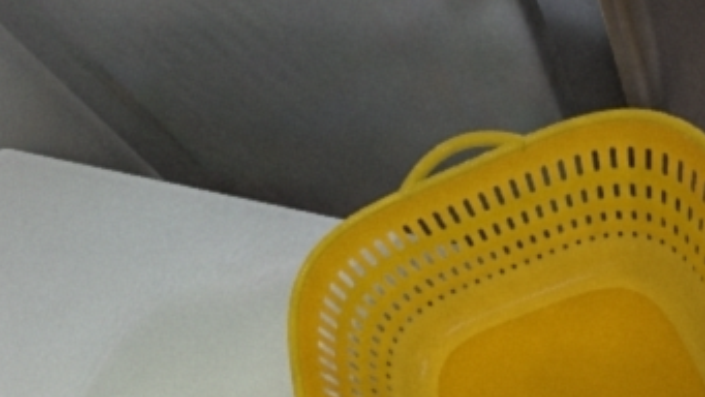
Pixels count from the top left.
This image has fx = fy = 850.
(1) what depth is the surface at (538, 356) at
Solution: Around 412 mm.
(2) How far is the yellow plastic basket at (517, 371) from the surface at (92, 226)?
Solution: Around 339 mm.
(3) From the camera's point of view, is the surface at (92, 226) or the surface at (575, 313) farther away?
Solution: The surface at (92, 226).
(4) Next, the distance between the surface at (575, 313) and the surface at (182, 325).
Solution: Around 237 mm.
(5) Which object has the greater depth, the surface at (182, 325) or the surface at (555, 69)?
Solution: The surface at (182, 325).
